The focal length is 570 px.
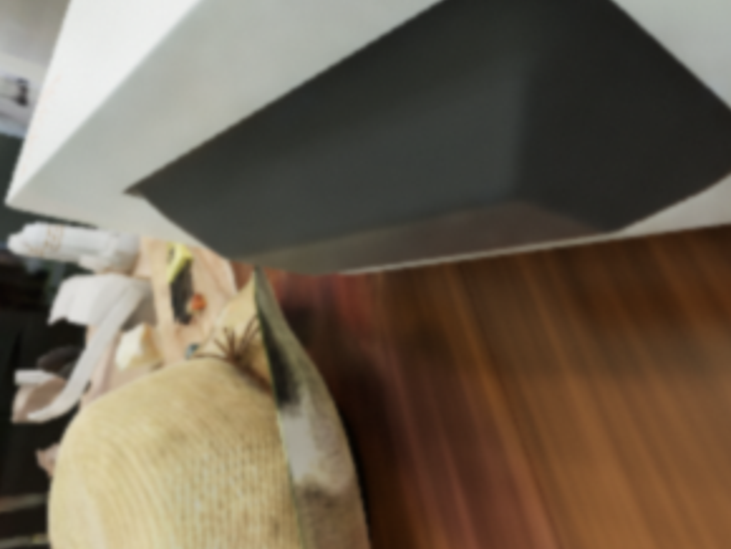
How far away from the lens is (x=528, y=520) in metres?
0.274

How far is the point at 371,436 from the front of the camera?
39.5 cm

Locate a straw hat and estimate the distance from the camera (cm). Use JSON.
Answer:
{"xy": [245, 522], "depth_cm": 34.0}

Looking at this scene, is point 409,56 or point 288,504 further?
point 288,504

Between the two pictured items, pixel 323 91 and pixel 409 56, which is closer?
pixel 409 56

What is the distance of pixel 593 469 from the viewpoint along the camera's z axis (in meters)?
0.246

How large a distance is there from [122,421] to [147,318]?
0.435 m

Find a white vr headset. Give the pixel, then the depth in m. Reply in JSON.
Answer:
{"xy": [99, 295], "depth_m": 0.758}

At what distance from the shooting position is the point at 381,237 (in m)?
0.174

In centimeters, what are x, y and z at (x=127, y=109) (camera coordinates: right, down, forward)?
(-5.7, -4.5, 17.2)

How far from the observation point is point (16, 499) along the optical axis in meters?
1.828

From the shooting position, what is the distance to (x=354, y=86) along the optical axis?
0.127m

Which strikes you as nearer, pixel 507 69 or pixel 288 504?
pixel 507 69

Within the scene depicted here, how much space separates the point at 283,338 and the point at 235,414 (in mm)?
51

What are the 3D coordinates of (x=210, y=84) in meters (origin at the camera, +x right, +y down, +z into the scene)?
(-0.033, -0.045, 0.146)

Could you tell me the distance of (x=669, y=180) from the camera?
12.3 cm

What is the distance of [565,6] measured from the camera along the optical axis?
0.085 metres

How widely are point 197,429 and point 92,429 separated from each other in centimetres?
5.2

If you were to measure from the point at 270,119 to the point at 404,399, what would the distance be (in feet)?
0.823
